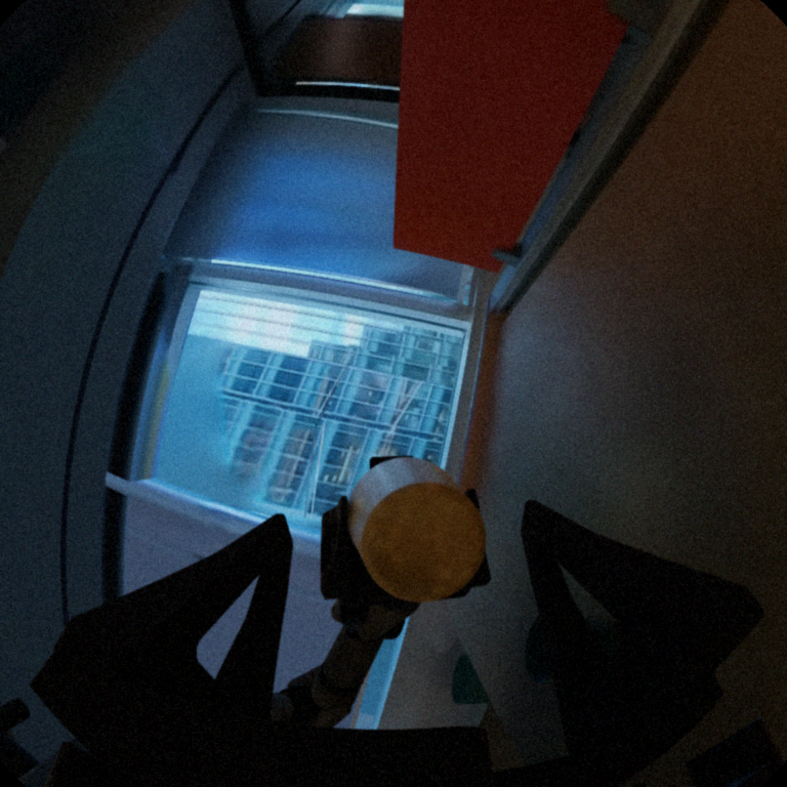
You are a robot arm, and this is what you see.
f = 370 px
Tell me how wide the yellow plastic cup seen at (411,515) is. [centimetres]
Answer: 5.3 cm
